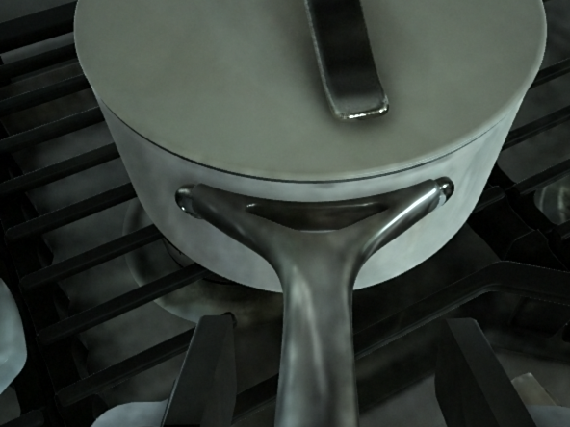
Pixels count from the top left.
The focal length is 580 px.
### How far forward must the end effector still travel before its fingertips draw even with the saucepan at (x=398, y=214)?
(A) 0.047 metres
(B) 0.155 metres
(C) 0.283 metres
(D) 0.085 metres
(D) 0.085 metres

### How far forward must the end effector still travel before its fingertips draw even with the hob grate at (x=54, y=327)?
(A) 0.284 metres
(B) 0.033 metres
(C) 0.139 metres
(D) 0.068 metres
(C) 0.139 metres

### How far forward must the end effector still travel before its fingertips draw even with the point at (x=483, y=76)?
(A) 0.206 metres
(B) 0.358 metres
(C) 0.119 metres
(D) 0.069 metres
(C) 0.119 metres

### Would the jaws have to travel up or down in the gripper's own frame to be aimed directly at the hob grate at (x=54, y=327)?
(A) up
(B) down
(B) down

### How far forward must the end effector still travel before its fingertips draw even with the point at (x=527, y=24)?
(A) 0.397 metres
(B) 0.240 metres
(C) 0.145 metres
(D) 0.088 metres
(C) 0.145 metres

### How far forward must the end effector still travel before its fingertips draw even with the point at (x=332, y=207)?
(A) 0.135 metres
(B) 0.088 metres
(B) 0.088 metres

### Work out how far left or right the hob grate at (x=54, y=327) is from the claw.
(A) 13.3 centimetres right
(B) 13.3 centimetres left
(B) 13.3 centimetres left

